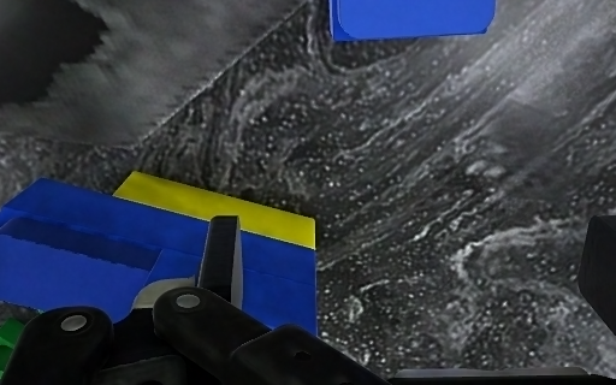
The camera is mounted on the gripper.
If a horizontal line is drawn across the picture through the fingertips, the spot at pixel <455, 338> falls below it.
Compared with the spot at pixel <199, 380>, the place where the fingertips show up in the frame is higher.
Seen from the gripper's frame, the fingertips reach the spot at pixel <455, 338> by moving 6.0 cm to the right, 13.3 cm down and 13.8 cm forward.
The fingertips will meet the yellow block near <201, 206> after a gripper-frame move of 7.1 cm to the left, 4.6 cm down and 12.4 cm forward.
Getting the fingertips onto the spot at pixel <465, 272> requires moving 6.3 cm to the right, 9.4 cm down and 14.0 cm forward.
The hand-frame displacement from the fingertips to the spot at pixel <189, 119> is 7.7 cm to the left, 1.2 cm down and 15.1 cm forward.
